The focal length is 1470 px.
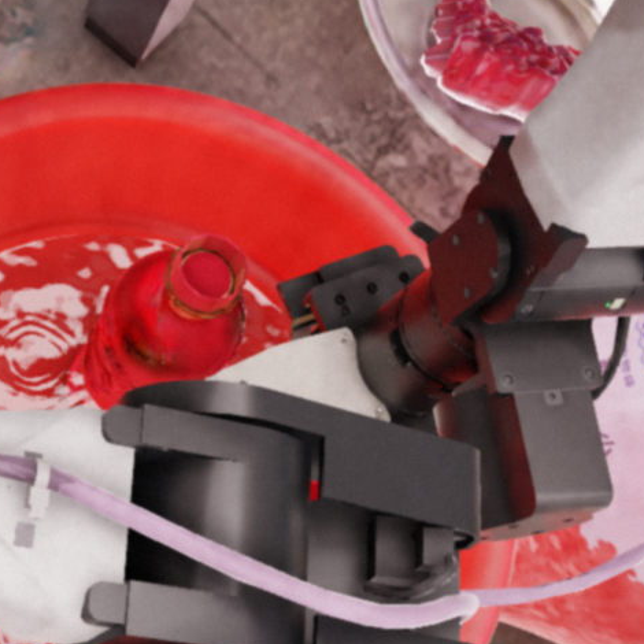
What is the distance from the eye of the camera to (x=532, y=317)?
0.575 meters

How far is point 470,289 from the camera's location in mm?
583

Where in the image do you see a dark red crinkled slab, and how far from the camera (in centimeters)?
[495, 59], 112.6 centimeters

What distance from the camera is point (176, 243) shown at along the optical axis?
1009 millimetres

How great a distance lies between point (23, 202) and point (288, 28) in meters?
0.323

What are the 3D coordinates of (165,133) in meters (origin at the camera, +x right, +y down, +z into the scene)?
(-0.100, -0.120, 0.929)

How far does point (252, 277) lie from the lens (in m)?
1.017

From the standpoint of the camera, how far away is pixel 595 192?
0.523 metres

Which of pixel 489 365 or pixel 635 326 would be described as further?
pixel 635 326

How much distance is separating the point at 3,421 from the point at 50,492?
0.024 metres

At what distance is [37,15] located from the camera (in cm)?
109.4

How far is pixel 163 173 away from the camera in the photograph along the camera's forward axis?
958mm

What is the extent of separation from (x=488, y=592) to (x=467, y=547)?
0.303 feet

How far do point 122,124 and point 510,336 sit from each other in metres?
0.390

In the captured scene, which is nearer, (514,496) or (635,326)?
(514,496)

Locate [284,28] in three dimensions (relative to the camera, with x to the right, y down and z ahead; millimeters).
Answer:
(-30, -233, 1168)

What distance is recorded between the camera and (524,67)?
1.140 meters

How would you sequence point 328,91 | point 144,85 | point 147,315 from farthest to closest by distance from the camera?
point 328,91, point 144,85, point 147,315
